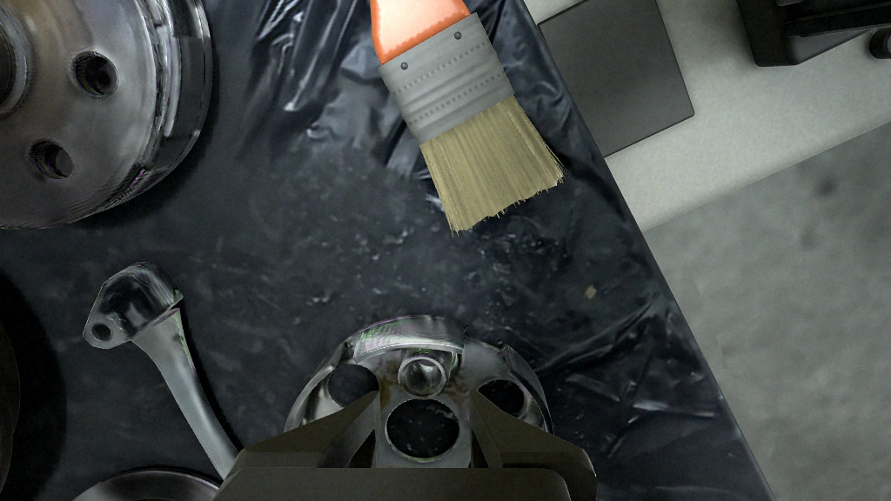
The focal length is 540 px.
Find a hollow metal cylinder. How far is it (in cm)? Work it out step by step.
Pixel: (411, 373)
Edge pixels: (399, 369), (448, 377)
Span in pixels = √((448 - 399)² + (377 - 369)²) = 50 px
Physical span ≈ 1.9 cm
Depth = focal length × physical span / span in pixels = 540 × 1.9 / 50 = 20.5 cm
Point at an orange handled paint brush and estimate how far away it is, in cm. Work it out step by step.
Pixel: (499, 167)
Edge pixels: (405, 122), (506, 76)
Span in pixels = √((506 - 405)² + (122 - 76)²) = 111 px
Physical span ≈ 3.7 cm
Depth = focal length × physical span / span in pixels = 540 × 3.7 / 111 = 18.0 cm
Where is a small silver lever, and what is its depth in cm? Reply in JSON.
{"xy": [115, 308], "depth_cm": 20.7}
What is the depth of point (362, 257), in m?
0.213
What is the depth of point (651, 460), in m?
0.240
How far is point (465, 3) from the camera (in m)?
0.186
